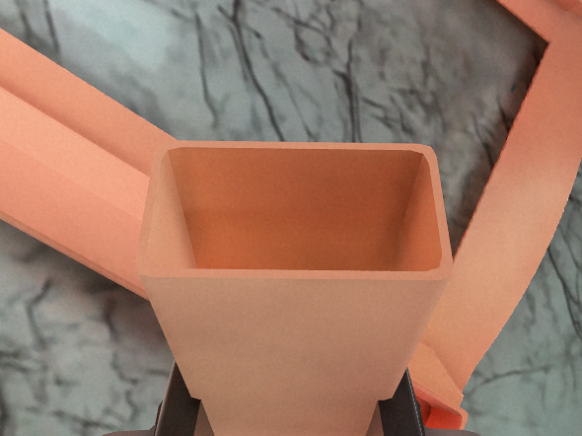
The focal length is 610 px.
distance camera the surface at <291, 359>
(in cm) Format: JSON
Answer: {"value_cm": 8.9}
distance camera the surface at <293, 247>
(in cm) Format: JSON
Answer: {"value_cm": 9.9}
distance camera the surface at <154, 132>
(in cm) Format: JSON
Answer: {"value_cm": 25.4}
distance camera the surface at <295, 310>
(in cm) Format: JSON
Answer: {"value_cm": 7.5}
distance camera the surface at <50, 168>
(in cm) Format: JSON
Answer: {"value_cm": 22.7}
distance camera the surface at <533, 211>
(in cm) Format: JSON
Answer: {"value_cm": 31.7}
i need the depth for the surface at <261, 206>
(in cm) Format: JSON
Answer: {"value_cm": 8.9}
